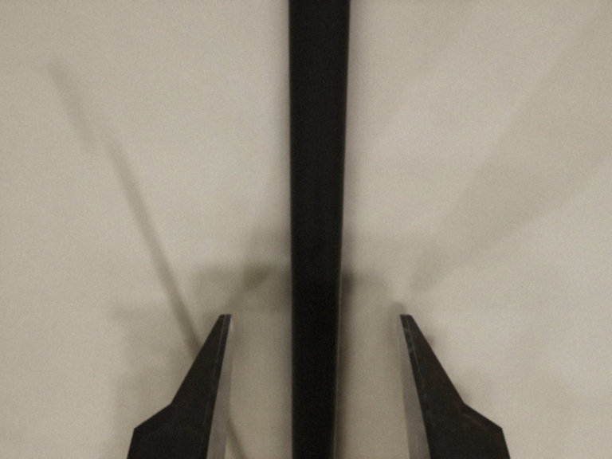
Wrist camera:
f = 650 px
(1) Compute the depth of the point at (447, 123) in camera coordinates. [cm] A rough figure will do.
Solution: 12 centimeters
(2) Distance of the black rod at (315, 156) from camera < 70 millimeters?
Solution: no
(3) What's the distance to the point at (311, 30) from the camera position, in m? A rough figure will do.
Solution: 0.11 meters
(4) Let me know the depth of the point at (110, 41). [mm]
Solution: 118 millimeters
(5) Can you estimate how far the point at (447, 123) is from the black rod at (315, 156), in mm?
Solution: 27 millimeters
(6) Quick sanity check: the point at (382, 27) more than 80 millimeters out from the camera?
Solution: yes
